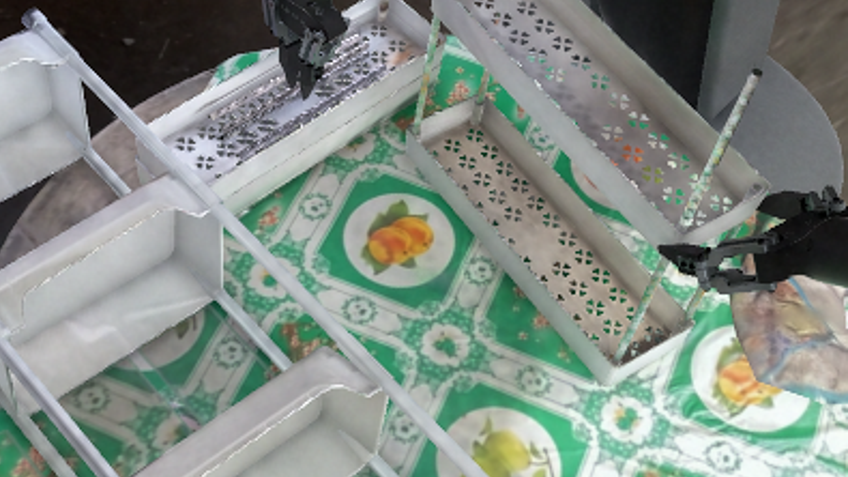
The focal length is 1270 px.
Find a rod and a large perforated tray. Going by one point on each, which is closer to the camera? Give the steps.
Rod: at (722, 138), depth ≈ 90.5 cm
Large perforated tray: at (612, 63), depth ≈ 112.5 cm
Comparison: 90.5 < 112.5
Answer: rod
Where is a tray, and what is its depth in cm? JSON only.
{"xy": [404, 24], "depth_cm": 137.5}
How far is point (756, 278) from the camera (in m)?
0.937
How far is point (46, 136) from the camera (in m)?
1.313
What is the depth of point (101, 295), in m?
1.205
